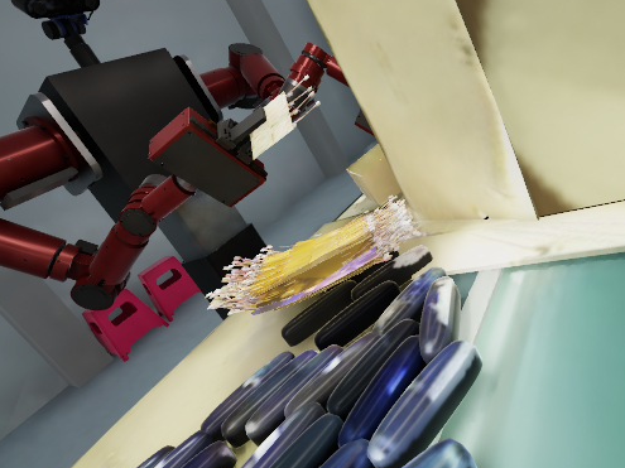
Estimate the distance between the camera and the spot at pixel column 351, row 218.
781 mm

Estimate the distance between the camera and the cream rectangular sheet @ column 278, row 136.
541 mm

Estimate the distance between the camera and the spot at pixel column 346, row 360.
332 mm

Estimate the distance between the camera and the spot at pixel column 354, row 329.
393 mm

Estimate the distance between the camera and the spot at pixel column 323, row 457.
268 mm

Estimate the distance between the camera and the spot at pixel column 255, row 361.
474 mm

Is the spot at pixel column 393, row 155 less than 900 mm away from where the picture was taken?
Yep

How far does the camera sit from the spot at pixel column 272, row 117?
574 mm

